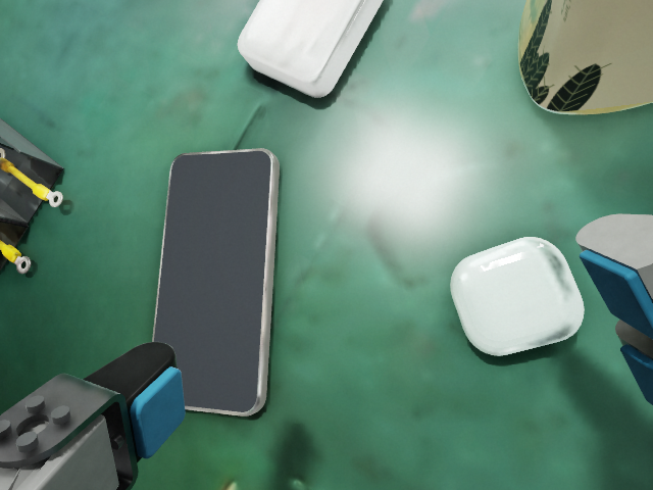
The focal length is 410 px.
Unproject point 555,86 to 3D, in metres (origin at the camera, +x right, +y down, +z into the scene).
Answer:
(0.107, -0.074, 0.193)

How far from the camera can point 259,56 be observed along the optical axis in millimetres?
251

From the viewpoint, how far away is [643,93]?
0.627 ft

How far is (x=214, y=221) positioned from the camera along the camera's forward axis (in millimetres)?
253

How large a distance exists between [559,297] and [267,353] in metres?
0.151

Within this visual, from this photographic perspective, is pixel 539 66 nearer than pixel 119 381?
No

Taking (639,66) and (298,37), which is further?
(298,37)

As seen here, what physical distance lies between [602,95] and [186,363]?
258 mm

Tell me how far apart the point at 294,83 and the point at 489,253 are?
152 millimetres

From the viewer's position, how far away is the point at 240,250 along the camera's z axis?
0.801 feet

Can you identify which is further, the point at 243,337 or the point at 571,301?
the point at 243,337

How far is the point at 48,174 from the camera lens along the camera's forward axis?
0.309m

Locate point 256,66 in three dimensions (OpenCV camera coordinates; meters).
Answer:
(-0.045, -0.114, 0.263)

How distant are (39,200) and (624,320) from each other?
358 mm

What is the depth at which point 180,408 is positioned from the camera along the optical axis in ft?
0.423

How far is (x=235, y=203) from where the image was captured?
9.87 inches

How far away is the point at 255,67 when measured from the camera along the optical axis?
10.50 inches
